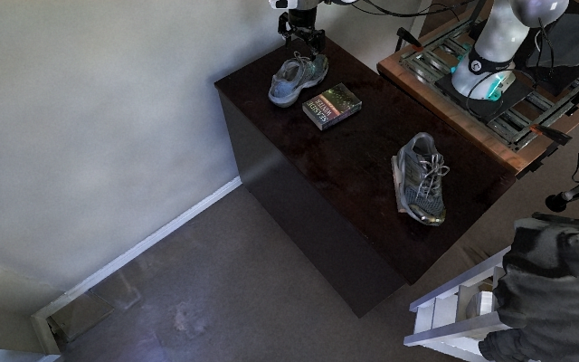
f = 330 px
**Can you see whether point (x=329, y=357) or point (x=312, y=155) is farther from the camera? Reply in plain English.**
Probably point (x=329, y=357).

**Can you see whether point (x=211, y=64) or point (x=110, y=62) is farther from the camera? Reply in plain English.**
Probably point (x=211, y=64).

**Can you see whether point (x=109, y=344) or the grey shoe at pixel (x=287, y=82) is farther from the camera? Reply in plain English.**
Probably point (x=109, y=344).

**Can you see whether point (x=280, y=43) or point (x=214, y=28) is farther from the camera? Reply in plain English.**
Probably point (x=280, y=43).

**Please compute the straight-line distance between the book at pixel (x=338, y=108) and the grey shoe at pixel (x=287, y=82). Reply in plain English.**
About 7.3 inches.

